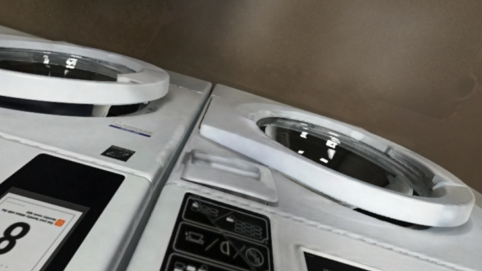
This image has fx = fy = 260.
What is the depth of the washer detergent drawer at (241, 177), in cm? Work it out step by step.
True size ≈ 14.6 cm
Edge pixels: (179, 159), (275, 188)
Size in pixels = √((275 - 179)² + (188 - 159)²) = 100 px
Depth = focal length · true size / size in pixels = 260 · 14.6 / 100 = 38.0 cm
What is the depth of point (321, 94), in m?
1.168
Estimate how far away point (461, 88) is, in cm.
112.1
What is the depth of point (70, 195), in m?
0.272
